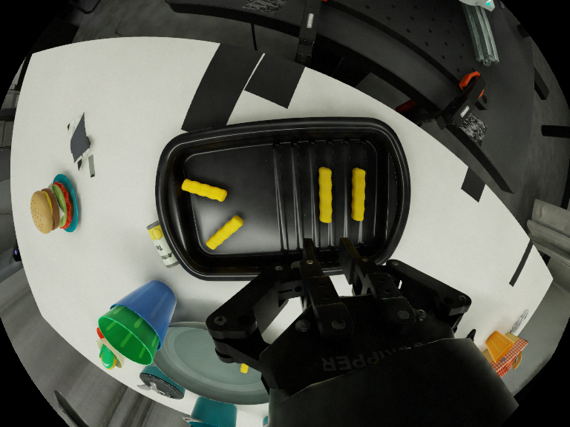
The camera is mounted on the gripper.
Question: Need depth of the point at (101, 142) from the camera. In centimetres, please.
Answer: 19.1

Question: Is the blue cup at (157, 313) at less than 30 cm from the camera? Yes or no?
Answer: Yes

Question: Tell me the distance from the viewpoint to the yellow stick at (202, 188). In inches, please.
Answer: 7.6

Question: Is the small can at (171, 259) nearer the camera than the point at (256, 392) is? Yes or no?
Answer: Yes

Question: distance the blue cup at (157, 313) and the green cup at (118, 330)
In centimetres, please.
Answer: 7.6

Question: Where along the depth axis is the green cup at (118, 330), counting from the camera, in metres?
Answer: 0.177

